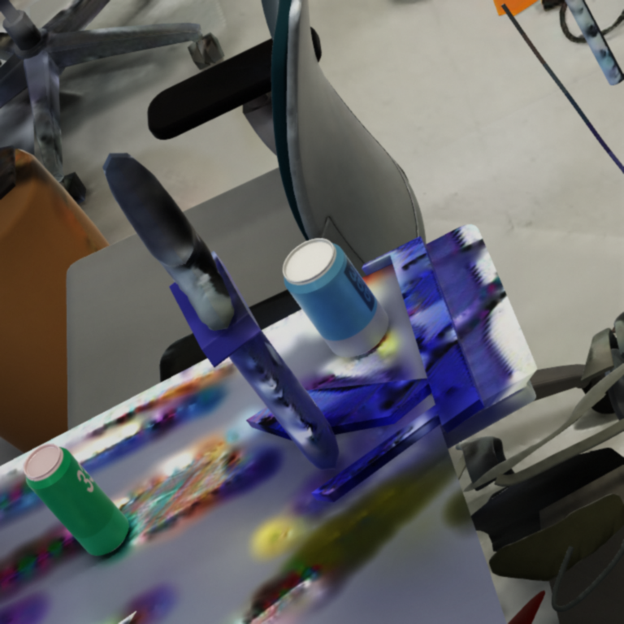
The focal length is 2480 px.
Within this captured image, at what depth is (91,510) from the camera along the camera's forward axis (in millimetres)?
2754

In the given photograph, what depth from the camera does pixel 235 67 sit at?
3.59 meters

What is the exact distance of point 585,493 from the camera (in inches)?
124.07

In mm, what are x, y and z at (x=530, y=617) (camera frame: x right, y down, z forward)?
(267, 373, 3025)

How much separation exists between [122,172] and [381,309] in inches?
16.74

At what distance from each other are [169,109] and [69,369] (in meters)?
0.41

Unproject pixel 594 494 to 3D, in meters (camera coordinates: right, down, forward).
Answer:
(0.358, 0.231, 3.142)

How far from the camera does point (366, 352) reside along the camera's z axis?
2.81 m

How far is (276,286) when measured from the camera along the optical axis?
3.43 metres

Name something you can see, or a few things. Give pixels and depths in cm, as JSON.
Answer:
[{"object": "green can", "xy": [77, 500], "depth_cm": 273.9}, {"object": "blue can", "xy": [345, 295], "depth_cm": 276.0}]

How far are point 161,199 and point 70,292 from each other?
1.15 m

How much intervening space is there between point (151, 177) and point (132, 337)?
992 mm

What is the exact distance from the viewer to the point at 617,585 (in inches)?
125.03

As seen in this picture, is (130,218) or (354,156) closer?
(130,218)

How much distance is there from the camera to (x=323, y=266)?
9.011 feet

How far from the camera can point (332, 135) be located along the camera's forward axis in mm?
3242

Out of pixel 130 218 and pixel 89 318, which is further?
pixel 89 318
